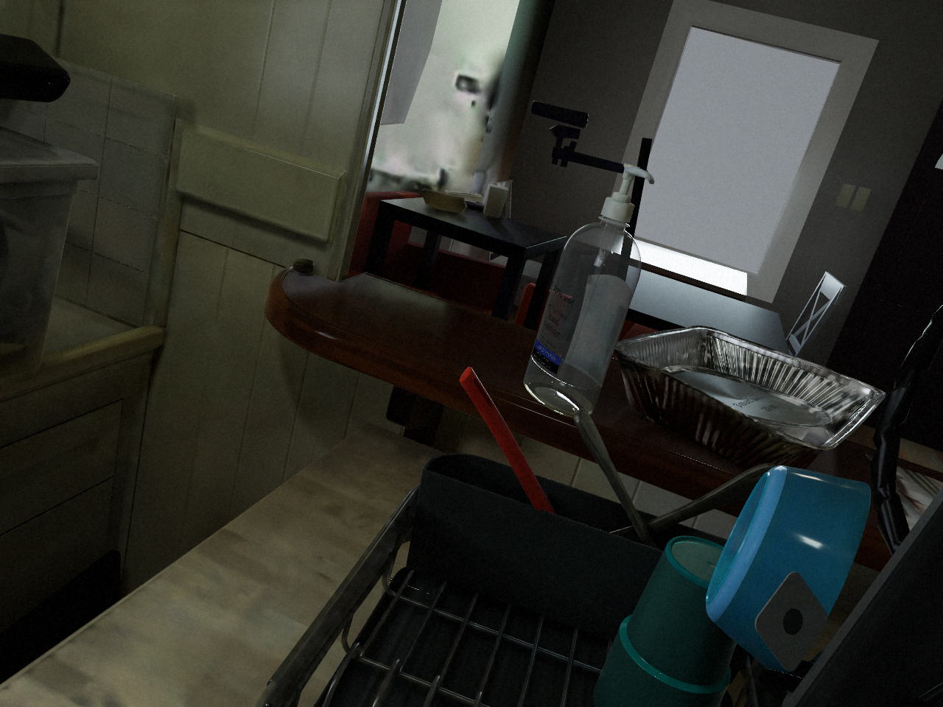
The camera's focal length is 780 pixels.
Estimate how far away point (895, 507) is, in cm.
31.9
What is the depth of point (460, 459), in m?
0.691
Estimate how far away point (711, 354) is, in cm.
111.0
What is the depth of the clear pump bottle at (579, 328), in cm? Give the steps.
Real size: about 21.1 cm
Endpoints: (552, 410), (615, 220)
Size in the image = sqrt((615 - 552)^2 + (410 - 220)^2) = 200 px
Distance from the camera = focal length * real size / size in the image = 780 * 21.1 / 200 = 82.3 cm
